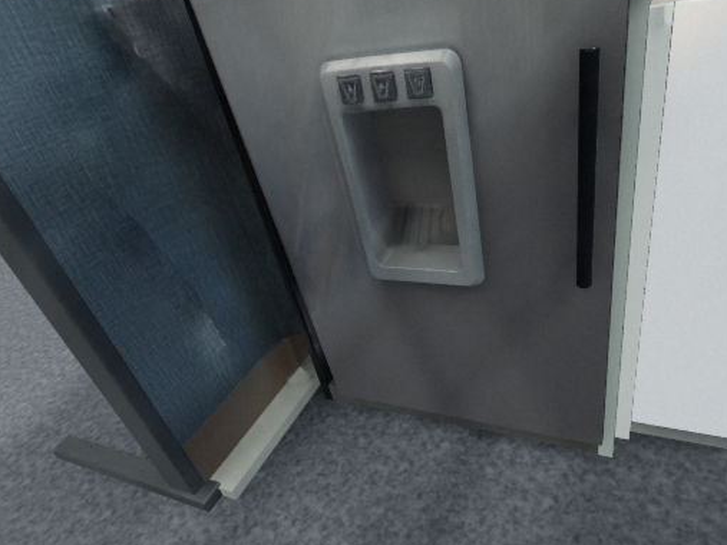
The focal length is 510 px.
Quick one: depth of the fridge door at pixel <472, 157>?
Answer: 39.1 cm
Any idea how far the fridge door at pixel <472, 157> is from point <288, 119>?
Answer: 16.5 cm
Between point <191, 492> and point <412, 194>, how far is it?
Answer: 41.6 cm
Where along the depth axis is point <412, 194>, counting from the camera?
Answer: 46.8 cm
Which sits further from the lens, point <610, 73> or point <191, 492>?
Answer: Point <191, 492>
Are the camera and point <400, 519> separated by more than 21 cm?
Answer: Yes
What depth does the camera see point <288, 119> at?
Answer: 45.2 cm
